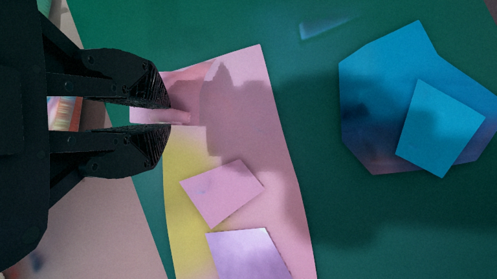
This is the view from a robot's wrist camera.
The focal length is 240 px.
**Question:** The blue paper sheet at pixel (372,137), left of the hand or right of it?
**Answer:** Right.

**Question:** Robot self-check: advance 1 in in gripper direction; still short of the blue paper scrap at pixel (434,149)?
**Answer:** Yes.

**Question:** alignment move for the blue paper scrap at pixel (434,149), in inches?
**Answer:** 9.4 in right / 1.2 in down.

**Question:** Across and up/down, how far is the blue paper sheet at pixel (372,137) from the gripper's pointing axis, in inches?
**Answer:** 7.3 in right / 0.8 in down.

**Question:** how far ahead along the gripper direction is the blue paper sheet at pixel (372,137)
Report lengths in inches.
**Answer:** 2.3 in.

